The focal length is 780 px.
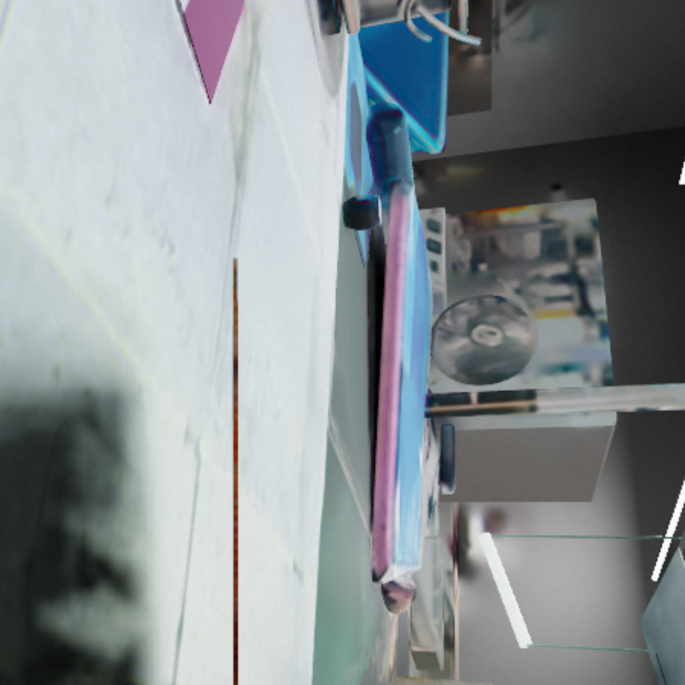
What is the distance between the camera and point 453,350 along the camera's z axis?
2035 millimetres

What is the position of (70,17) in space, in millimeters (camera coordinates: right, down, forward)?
(-114, -132, 337)

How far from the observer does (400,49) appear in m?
1.88

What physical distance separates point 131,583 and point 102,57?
238 millimetres

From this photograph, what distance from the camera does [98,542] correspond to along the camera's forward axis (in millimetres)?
310

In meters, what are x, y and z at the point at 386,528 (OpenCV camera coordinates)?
(0.068, 0.299, 1.229)

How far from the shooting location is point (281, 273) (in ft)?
2.21

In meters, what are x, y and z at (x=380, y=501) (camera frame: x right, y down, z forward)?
(0.059, 0.257, 1.242)

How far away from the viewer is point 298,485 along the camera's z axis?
683 mm

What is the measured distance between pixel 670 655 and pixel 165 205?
0.57 metres

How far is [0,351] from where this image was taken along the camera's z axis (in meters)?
0.26

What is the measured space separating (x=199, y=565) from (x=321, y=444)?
375mm

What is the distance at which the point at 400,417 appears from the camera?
1289 millimetres

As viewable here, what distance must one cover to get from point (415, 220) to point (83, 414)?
123.4 centimetres

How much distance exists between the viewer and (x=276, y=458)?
612 mm

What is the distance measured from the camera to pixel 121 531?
0.33 m
